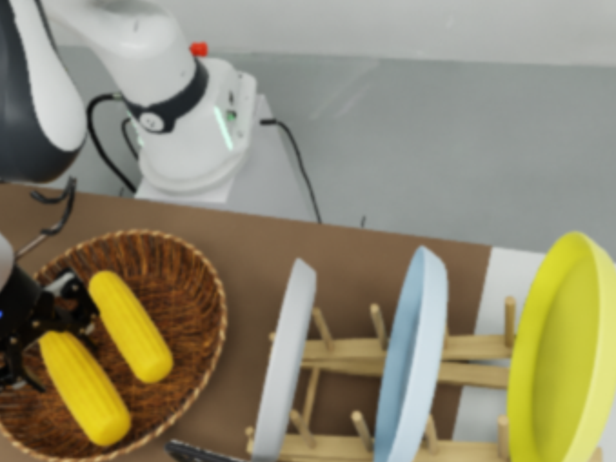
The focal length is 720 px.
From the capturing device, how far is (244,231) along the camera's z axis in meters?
0.869

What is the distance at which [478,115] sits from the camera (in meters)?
1.892

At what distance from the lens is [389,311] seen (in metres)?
0.764

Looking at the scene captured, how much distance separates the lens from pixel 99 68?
7.789 ft

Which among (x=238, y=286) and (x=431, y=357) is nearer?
(x=431, y=357)

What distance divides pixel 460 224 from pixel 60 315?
1.168 metres

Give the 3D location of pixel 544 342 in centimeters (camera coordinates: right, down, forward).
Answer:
(19.4, 9.2, 59.7)

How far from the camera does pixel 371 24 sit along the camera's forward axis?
2.008 meters

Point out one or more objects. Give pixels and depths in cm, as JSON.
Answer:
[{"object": "light blue plate", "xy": [407, 350], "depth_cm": 66.4}, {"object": "yellow-green plate", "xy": [573, 371], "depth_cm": 51.8}, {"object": "yellow corn cob", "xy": [80, 379], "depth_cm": 73.0}, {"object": "wooden plate rack", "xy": [347, 359], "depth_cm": 70.2}, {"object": "gray plate", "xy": [293, 306], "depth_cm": 57.0}]

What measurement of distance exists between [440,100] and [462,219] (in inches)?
15.72

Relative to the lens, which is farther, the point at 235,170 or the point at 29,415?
the point at 235,170

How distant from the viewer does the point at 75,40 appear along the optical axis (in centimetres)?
245.4

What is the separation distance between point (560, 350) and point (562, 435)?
0.227ft

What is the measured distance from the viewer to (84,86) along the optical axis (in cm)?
233.5

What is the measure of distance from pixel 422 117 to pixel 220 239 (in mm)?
1180

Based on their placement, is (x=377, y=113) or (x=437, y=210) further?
(x=377, y=113)

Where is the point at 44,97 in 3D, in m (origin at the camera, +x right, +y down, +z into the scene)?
(-0.201, -0.102, 0.542)

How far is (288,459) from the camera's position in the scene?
26.93 inches
